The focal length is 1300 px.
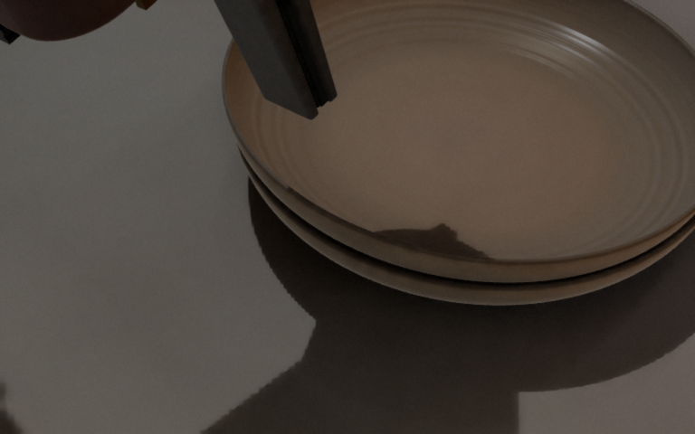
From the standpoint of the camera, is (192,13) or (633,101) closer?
(633,101)

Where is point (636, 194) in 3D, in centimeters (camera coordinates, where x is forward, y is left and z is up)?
(48.7, -10.8, 0.8)

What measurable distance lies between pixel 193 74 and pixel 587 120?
0.551 feet

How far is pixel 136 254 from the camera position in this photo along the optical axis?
48.3 cm

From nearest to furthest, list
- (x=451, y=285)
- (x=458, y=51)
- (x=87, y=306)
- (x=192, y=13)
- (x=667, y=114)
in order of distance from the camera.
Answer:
(x=451, y=285) → (x=87, y=306) → (x=667, y=114) → (x=458, y=51) → (x=192, y=13)

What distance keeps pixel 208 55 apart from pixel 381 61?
3.09 inches

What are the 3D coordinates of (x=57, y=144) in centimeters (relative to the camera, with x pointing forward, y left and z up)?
(52.4, 11.7, 2.9)

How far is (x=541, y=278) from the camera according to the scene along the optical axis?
433mm

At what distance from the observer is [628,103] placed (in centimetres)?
52.8

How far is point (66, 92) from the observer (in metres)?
0.55

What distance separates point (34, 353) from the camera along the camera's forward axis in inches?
17.71

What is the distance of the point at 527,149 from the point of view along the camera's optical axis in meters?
0.51

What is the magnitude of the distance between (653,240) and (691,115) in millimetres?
92

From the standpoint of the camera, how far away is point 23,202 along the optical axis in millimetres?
501

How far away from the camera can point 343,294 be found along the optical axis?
47.2 centimetres

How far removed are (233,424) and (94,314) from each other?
70 mm

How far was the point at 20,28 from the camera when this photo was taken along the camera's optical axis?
0.32 m

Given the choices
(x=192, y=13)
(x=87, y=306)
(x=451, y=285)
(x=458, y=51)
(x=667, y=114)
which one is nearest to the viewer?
(x=451, y=285)

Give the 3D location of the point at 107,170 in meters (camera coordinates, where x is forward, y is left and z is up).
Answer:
(0.514, 0.095, 0.018)

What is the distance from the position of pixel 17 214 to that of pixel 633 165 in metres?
0.24

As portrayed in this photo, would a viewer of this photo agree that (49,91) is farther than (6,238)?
Yes

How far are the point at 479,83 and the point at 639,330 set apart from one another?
0.427 feet

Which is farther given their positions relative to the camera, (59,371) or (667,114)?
(667,114)
